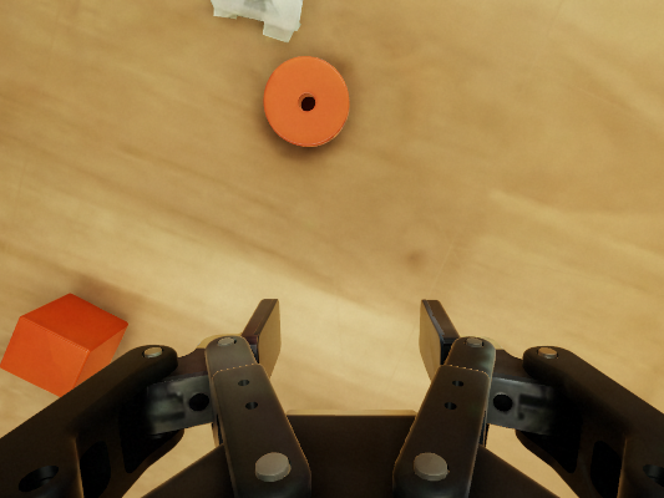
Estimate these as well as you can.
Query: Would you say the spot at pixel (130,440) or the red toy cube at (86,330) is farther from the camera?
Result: red toy cube at (86,330)
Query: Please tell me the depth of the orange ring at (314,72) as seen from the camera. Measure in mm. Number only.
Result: 179
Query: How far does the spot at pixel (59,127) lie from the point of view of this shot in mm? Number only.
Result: 202
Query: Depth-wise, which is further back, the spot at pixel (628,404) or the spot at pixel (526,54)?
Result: spot at pixel (526,54)
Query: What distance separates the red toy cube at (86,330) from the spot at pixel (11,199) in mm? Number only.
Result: 75
